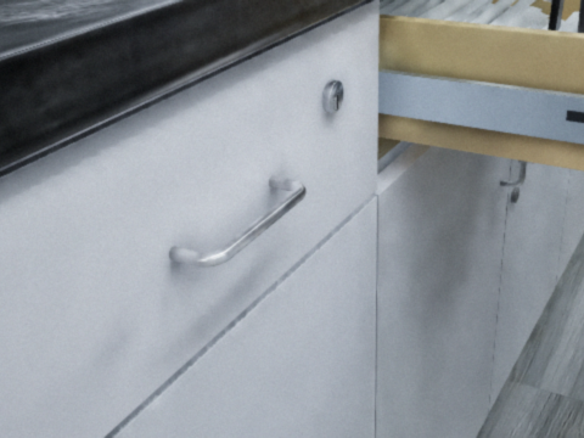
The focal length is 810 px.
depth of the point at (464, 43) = 62cm.
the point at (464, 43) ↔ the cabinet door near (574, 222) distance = 109cm.
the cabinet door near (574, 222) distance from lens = 161cm.
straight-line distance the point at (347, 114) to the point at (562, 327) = 118cm.
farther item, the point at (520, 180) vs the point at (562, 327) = The point at (562, 327).
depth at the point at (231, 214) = 48cm.
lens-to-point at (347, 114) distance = 59cm.
